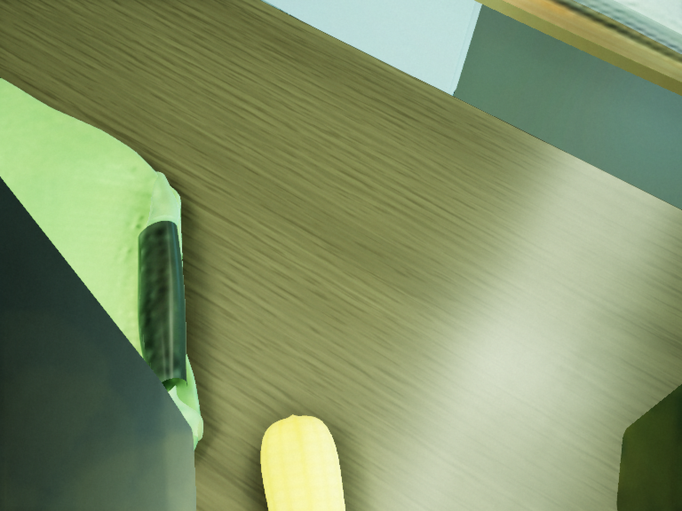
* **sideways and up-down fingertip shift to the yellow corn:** 0.6 inches left, 1.3 inches down
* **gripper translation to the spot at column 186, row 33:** 2.4 inches left, 2.6 inches up, 6.8 inches forward
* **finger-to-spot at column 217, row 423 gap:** 3.9 inches
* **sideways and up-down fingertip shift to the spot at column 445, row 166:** 1.0 inches right, 0.9 inches up
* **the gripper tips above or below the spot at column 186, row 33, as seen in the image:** below
